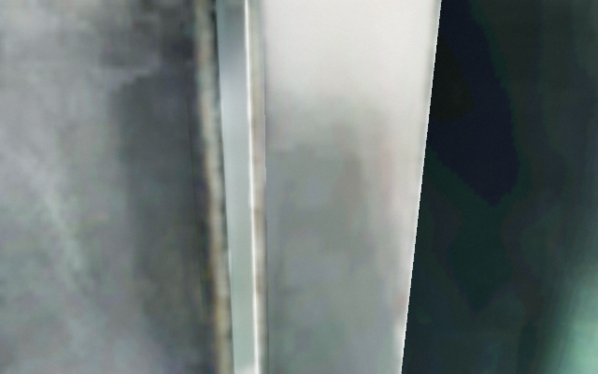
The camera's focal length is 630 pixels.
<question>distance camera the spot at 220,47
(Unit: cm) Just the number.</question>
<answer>10.2</answer>
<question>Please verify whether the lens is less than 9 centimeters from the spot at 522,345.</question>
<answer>No</answer>
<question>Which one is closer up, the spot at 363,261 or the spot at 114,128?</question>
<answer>spot at 363,261</answer>
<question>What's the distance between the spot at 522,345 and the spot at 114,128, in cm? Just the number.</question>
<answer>12.7</answer>
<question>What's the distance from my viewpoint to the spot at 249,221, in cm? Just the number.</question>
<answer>8.0</answer>
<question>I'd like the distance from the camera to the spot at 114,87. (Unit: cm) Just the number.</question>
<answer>11.1</answer>
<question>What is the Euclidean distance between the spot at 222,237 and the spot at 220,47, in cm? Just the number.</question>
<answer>4.0</answer>
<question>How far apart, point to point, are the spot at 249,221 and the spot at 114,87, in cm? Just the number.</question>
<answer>4.6</answer>
